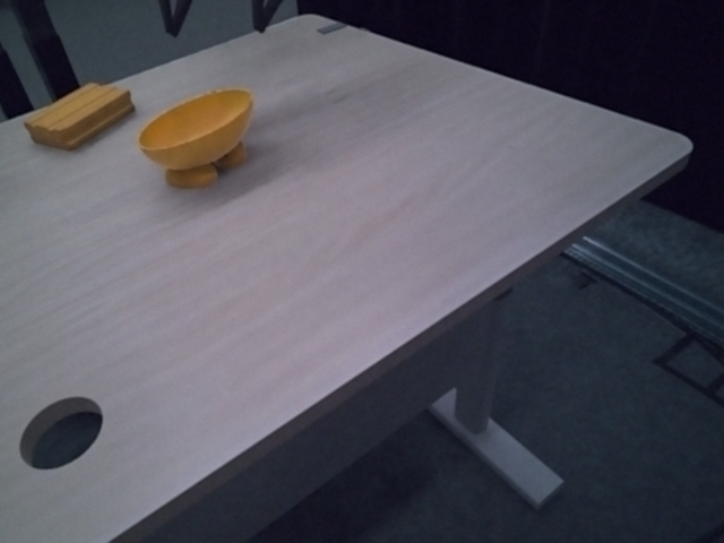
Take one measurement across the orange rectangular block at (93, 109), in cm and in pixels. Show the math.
Real size ≈ 12.3 cm
Edges: (35, 142), (128, 90)
Size in pixels = √((128 - 35)² + (142 - 90)²) = 107 px
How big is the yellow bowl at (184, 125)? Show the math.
Real size ≈ 10.3 cm
Edges: (155, 163), (252, 115)
Size in pixels = √((252 - 155)² + (163 - 115)²) = 108 px
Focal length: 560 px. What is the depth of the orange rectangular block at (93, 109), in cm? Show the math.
Depth = focal length × real size / size in pixels = 560 × 12.3 / 107 = 64.4 cm
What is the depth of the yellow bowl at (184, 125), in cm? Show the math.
Depth = focal length × real size / size in pixels = 560 × 10.3 / 108 = 53.4 cm
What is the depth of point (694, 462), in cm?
89.7
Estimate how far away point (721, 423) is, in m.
0.94
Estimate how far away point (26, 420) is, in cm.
35.0
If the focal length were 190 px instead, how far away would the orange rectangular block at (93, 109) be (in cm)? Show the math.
Depth = focal length × real size / size in pixels = 190 × 12.3 / 107 = 21.8 cm
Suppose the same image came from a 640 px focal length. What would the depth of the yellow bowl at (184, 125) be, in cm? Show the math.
Depth = focal length × real size / size in pixels = 640 × 10.3 / 108 = 61.0 cm
